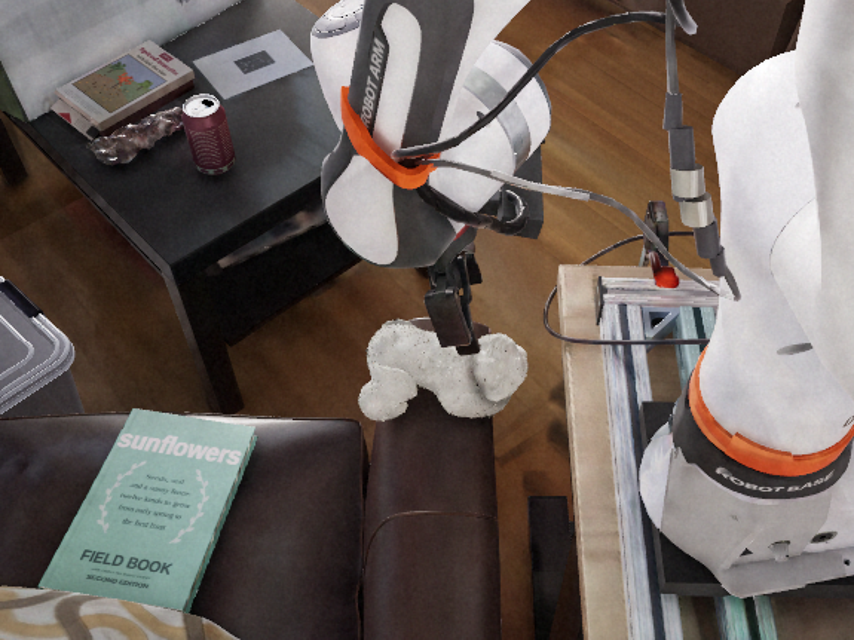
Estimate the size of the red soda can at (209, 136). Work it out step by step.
Actual size ≈ 12.8 cm
Endpoints: (197, 95), (220, 173)
Size in pixels = √((220 - 197)² + (173 - 95)²) = 81 px
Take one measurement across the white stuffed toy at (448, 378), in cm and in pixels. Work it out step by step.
Actual size ≈ 15.5 cm
Endpoints: (368, 367), (516, 388)
Size in pixels = √((516 - 368)² + (388 - 367)²) = 149 px
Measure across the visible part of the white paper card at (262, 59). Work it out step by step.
Actual size ≈ 17.7 cm
Endpoints: (208, 80), (296, 47)
Size in pixels = √((296 - 208)² + (80 - 47)²) = 94 px
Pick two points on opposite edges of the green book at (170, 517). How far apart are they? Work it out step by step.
Actual size ≈ 16.2 cm
Endpoints: (92, 486), (217, 536)
Size in pixels = √((217 - 92)² + (536 - 486)²) = 135 px
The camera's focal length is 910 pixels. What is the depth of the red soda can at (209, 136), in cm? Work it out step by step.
Depth = focal length · actual size / size in pixels = 910 · 12.8 / 81 = 143.8 cm
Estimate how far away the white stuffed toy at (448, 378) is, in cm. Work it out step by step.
Depth = focal length · actual size / size in pixels = 910 · 15.5 / 149 = 94.7 cm
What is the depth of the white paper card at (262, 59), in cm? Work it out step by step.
Depth = focal length · actual size / size in pixels = 910 · 17.7 / 94 = 171.4 cm
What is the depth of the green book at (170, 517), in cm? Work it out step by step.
Depth = focal length · actual size / size in pixels = 910 · 16.2 / 135 = 109.2 cm
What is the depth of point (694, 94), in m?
2.355
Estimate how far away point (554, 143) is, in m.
2.229
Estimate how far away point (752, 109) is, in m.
0.535
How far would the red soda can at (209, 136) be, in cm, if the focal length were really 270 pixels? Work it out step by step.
Depth = focal length · actual size / size in pixels = 270 · 12.8 / 81 = 42.7 cm
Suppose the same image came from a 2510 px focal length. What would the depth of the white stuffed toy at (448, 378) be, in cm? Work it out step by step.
Depth = focal length · actual size / size in pixels = 2510 · 15.5 / 149 = 261.1 cm
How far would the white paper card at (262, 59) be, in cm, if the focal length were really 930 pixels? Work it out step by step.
Depth = focal length · actual size / size in pixels = 930 · 17.7 / 94 = 175.1 cm
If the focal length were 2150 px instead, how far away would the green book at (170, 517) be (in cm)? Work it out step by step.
Depth = focal length · actual size / size in pixels = 2150 · 16.2 / 135 = 258.0 cm
